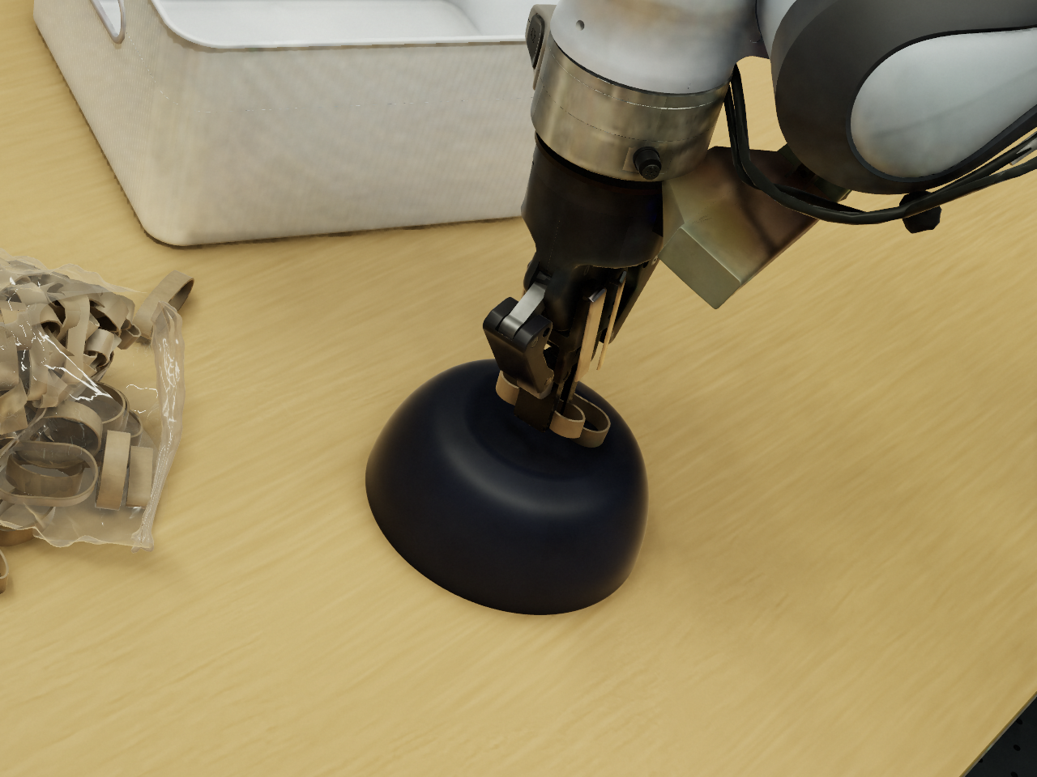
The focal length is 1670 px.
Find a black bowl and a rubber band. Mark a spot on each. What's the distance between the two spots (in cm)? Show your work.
Black bowl: at (460, 475), depth ≈ 90.8 cm
Rubber band: at (563, 423), depth ≈ 90.1 cm
Gap across the image ≈ 6.3 cm
Depth gap = 90.8 - 90.1 = 0.7 cm
Total distance = √(gap across the image² + depth gap²) = √(6.3² + 0.7²) = 6.3 cm
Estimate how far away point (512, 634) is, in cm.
91.5
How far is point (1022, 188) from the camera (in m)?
1.471
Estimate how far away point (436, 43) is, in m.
1.041
